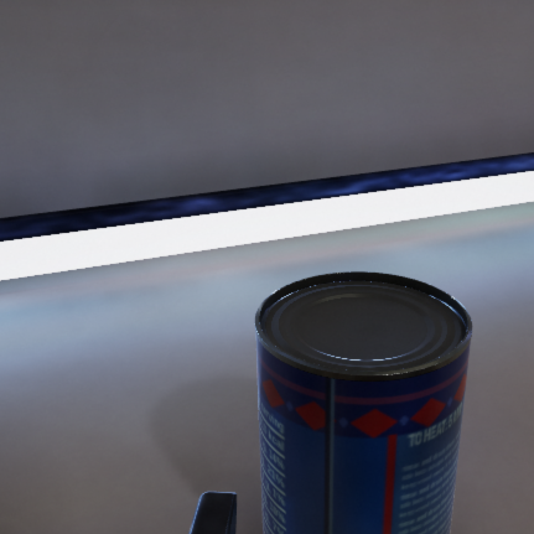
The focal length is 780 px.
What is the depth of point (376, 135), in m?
0.603
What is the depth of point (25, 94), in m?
0.502
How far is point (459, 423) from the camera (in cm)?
26.7
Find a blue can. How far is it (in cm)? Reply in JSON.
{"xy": [354, 440], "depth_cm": 24.6}
